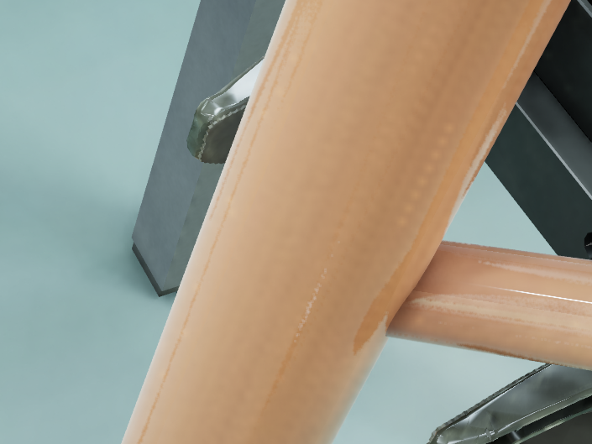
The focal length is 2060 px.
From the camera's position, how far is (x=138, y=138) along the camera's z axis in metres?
1.391

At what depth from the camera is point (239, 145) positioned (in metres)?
0.310

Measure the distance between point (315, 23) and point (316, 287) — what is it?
0.166ft

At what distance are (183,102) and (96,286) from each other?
0.550ft

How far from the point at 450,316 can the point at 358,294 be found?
0.058ft

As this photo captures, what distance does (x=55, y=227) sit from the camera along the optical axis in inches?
52.45

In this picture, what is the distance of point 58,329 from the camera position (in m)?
1.287

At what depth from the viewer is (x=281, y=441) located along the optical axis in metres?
0.351

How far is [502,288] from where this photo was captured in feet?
1.047

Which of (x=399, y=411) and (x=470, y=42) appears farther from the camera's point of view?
(x=399, y=411)

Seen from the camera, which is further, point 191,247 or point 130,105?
point 130,105

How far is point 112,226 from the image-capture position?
134.3cm

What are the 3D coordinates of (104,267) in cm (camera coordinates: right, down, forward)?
(-12.3, 2.9, 132.3)

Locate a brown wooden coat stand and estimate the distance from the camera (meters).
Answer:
(319, 241), 0.304 meters

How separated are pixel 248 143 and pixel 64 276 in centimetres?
101.7

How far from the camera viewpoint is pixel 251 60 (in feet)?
3.728

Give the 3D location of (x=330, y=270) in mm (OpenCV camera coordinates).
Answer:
(5, 7, 309)

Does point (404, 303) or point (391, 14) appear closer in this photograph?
point (391, 14)
